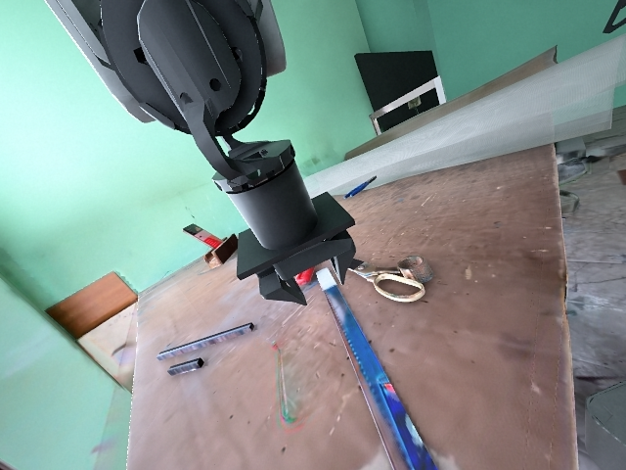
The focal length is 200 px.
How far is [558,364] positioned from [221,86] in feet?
0.89

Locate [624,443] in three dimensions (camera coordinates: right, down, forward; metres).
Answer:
(0.658, 0.439, 0.427)

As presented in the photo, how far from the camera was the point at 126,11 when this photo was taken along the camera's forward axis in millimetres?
79

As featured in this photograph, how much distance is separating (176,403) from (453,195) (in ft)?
2.00

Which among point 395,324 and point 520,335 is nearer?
point 520,335

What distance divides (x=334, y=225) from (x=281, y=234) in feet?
0.14

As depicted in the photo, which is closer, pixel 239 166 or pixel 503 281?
pixel 239 166

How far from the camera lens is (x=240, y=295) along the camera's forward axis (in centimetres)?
47.2

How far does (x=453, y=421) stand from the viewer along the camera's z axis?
0.461 feet

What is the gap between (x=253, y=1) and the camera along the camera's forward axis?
0.10 metres

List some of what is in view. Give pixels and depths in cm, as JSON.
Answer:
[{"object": "brown phone stand", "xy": [211, 259], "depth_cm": 76.5}, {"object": "reddish-brown board", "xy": [80, 313], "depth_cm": 78.7}, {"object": "long flat blue strip", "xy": [396, 444], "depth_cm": 14.1}, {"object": "scissors", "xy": [420, 274], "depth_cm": 26.4}, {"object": "whitish mesh roll", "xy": [563, 93], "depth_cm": 43.9}]

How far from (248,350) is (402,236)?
0.33 metres

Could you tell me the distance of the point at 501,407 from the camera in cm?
13.6

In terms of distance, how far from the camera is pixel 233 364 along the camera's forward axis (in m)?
0.28

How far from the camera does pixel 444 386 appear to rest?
16.0cm

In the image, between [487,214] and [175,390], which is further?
[487,214]

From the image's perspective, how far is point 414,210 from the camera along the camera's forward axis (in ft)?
1.55

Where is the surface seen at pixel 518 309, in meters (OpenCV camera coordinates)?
(0.189, 0.069, 0.185)
